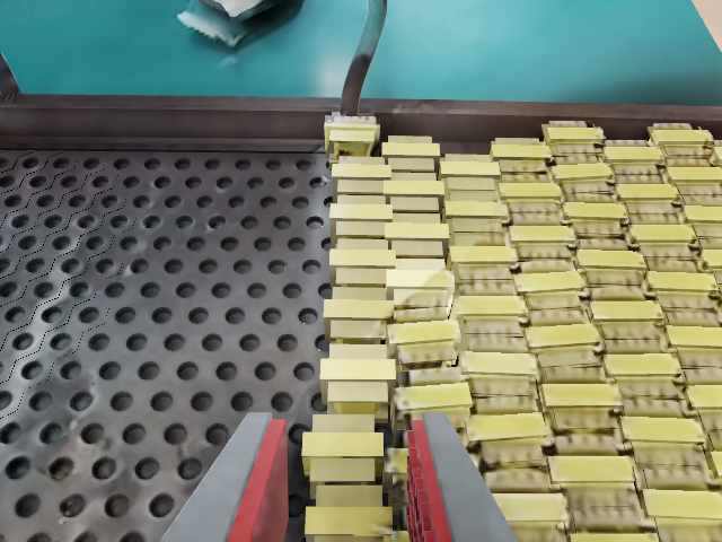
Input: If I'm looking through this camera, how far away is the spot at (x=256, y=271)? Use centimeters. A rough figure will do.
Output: 19 cm
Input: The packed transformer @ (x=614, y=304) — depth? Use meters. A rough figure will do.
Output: 0.17 m
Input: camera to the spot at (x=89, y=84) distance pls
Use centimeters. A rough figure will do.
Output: 25 cm
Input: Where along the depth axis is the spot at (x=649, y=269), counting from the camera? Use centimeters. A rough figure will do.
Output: 17 cm
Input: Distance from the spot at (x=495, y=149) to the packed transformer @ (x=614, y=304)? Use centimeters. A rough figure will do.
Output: 6 cm
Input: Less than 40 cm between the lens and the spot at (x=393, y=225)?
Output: yes
